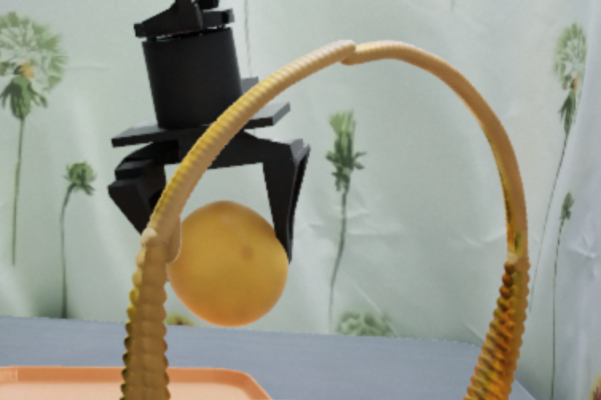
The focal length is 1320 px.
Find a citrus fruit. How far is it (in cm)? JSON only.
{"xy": [220, 262], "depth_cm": 81.0}
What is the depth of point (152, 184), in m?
0.848
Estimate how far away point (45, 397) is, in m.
1.022
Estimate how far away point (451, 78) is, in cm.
62.2
